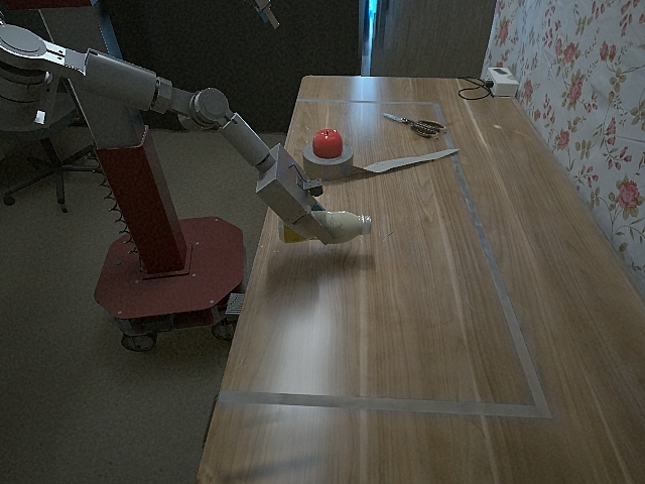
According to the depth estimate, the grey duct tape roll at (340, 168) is 1023 millimeters from the camera.
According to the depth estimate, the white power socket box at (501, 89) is 1377 millimeters from the camera.
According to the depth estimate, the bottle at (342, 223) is 776 millimeters from the camera.
